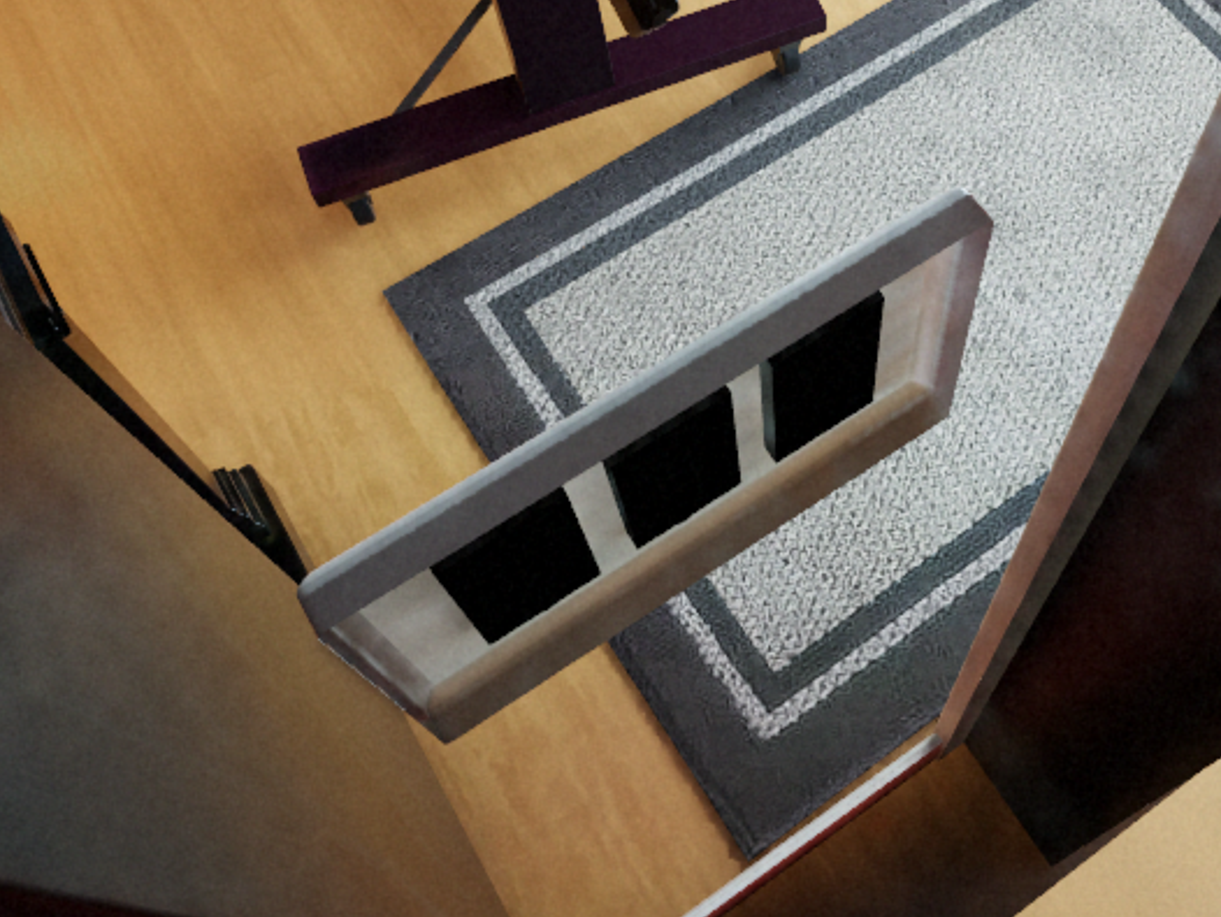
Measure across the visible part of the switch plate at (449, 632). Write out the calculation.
Physical size ≈ 18.3 cm
Edge pixels: (357, 671), (977, 297)
Apparent size = √((977 - 357)² + (671 - 297)²) = 724 px
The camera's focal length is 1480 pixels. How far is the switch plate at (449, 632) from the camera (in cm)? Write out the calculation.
Depth = focal length · physical size / apparent size = 1480 · 18.3 / 724 = 37.4 cm
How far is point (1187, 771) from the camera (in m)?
0.913
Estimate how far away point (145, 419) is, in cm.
119.7
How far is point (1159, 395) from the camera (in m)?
0.664
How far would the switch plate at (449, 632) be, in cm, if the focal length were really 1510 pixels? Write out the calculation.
Depth = focal length · physical size / apparent size = 1510 · 18.3 / 724 = 38.2 cm
